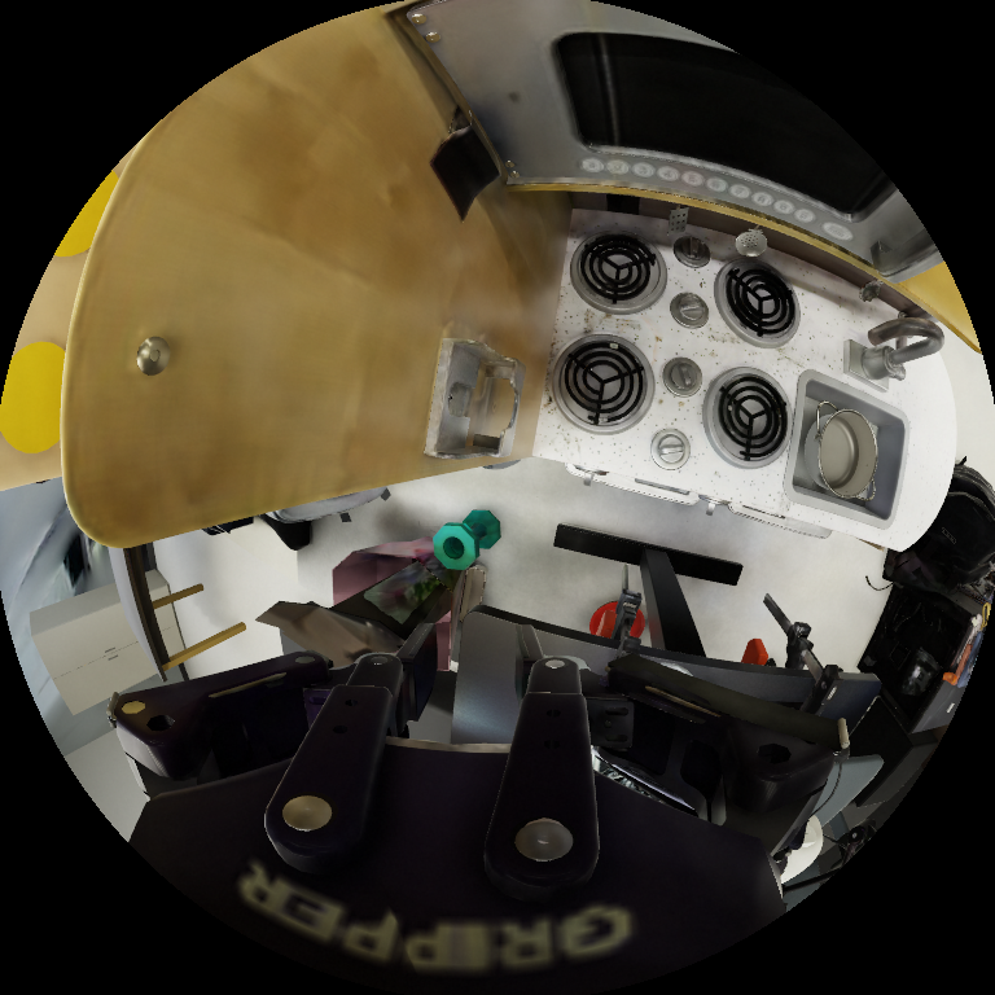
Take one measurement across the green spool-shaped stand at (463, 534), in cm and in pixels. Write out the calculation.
True size: about 10.9 cm
Endpoints: (452, 522), (479, 552)
Apparent size = sqrt((479 - 452)^2 + (552 - 522)^2) = 40 px
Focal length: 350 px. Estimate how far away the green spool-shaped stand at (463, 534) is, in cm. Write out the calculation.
Depth = focal length * true size / apparent size = 350 * 10.9 / 40 = 95.4 cm
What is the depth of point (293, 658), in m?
0.07
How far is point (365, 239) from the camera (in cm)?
10.5
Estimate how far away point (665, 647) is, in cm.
45.7
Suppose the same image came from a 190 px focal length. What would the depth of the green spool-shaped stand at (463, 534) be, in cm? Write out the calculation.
Depth = focal length * true size / apparent size = 190 * 10.9 / 40 = 51.8 cm
